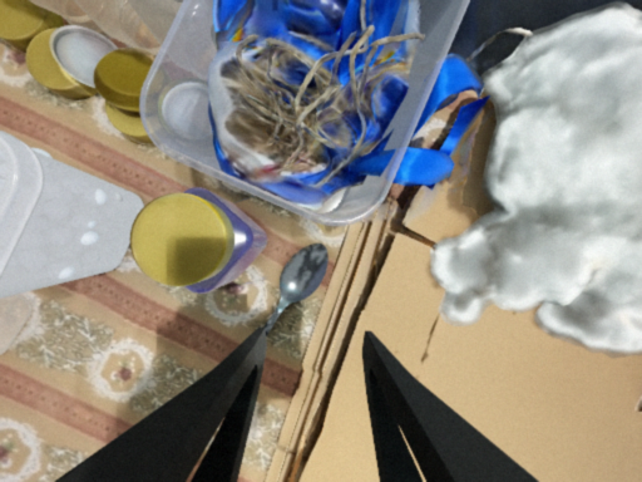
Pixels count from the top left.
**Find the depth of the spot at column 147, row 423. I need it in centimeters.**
Roughly 4.7 centimeters.

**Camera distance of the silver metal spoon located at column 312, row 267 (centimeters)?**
Roughly 21.8 centimeters from the viewpoint.

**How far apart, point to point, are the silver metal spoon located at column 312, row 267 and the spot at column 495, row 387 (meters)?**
About 0.217 meters apart.

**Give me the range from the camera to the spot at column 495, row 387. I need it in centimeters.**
That's 21.6 centimeters.

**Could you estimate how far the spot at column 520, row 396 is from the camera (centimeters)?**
Depth: 21.7 centimeters.

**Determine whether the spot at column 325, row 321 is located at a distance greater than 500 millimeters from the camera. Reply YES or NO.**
NO

